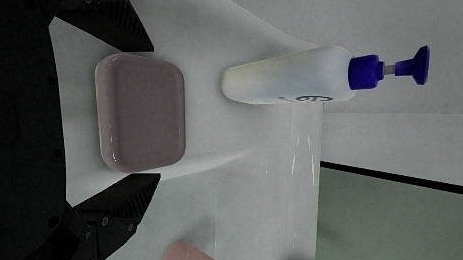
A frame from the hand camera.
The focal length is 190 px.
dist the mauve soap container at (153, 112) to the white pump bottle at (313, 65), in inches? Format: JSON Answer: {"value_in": 5.9}
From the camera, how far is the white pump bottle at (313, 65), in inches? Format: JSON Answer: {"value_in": 6.8}
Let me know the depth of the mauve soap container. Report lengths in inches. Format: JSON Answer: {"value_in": 6.6}
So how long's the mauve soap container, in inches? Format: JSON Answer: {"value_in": 3.8}
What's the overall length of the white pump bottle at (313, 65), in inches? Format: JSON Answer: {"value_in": 5.9}
